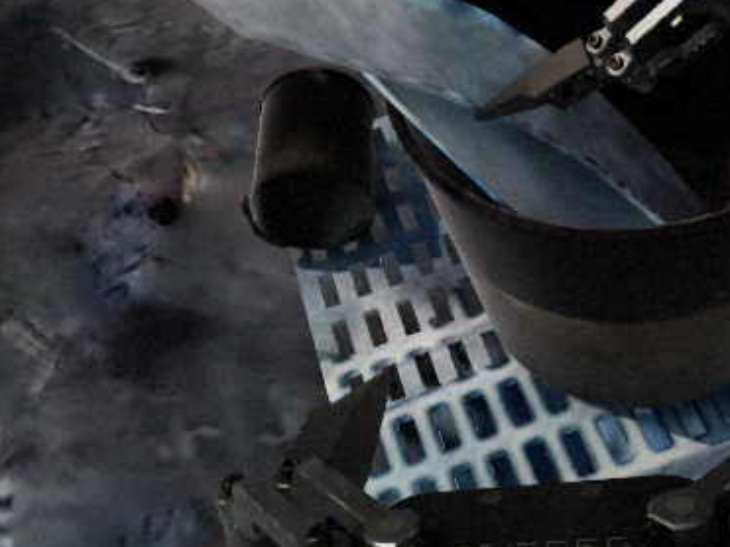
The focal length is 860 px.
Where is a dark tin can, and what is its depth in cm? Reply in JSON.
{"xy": [319, 140], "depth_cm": 51.1}
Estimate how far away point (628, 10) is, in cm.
30.7
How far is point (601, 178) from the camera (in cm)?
43.0
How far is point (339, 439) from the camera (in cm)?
21.3
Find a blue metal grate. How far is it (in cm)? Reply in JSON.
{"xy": [719, 439], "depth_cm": 42.4}
